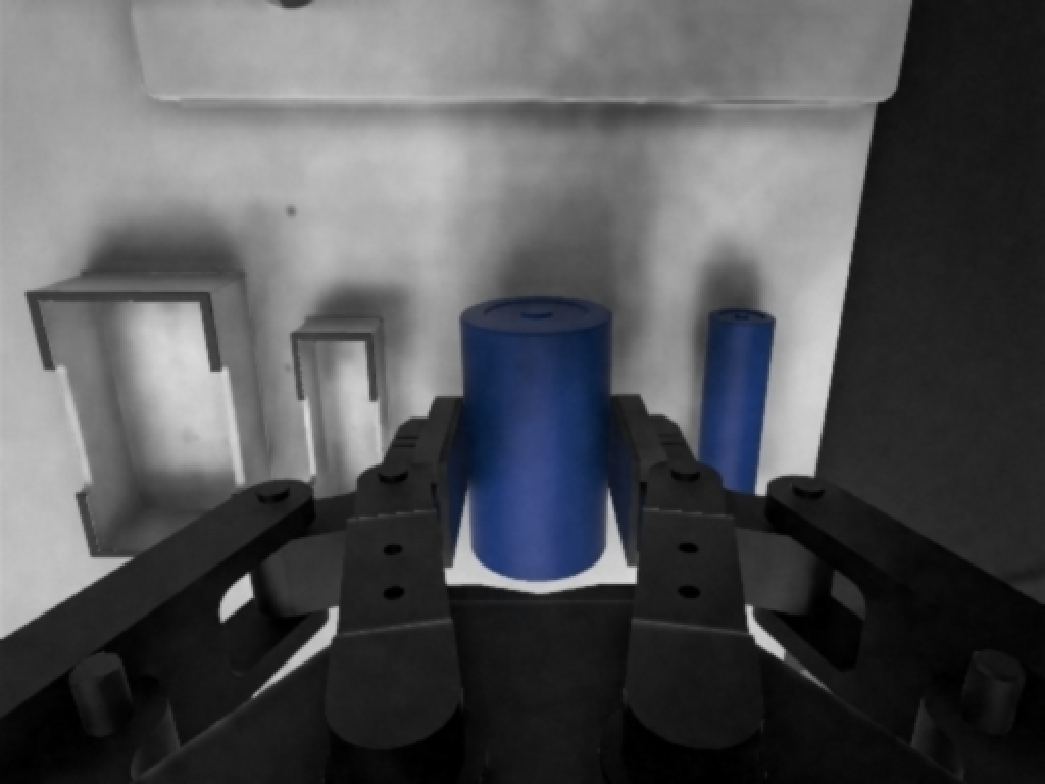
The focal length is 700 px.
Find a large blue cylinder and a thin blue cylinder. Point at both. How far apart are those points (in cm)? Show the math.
Large blue cylinder: at (562, 431), depth ≈ 14.4 cm
Thin blue cylinder: at (739, 439), depth ≈ 16.3 cm
Gap across the image ≈ 4.3 cm
Depth gap = 16.3 − 14.4 = 1.9 cm
Total distance = √(gap across the image² + depth gap²) = √(4.3² + 1.9²) = 4.7 cm
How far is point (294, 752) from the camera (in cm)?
6.6
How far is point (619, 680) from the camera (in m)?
0.074
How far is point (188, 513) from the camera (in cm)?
18.6
